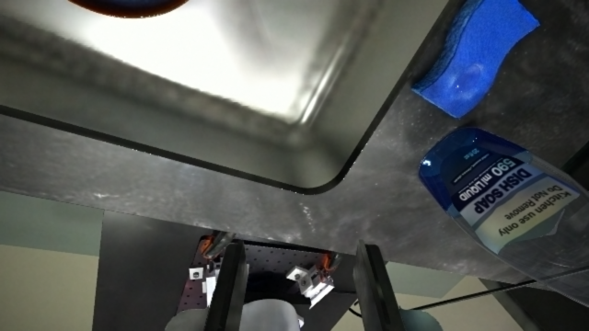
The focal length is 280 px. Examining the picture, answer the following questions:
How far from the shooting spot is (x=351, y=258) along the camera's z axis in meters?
0.638

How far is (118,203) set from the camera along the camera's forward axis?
0.997ft

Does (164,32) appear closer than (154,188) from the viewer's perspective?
No

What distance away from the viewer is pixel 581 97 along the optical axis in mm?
360

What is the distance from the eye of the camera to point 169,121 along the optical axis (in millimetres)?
347

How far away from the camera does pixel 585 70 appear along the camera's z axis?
1.106ft

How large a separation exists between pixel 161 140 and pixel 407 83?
274 mm

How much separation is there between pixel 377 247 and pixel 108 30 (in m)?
0.394

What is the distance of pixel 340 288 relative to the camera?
0.694 metres

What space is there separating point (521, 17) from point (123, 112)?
419mm

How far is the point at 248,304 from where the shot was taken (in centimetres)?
52.1

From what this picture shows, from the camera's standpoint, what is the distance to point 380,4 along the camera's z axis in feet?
1.215

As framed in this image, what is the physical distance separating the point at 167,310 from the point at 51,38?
537 mm

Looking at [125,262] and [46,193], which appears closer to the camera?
[46,193]

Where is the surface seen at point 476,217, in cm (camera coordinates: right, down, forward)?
(18.4, 5.3, 28.3)

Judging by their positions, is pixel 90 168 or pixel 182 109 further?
pixel 182 109

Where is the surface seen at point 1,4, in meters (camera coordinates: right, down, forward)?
(-0.318, -0.175, 0.304)
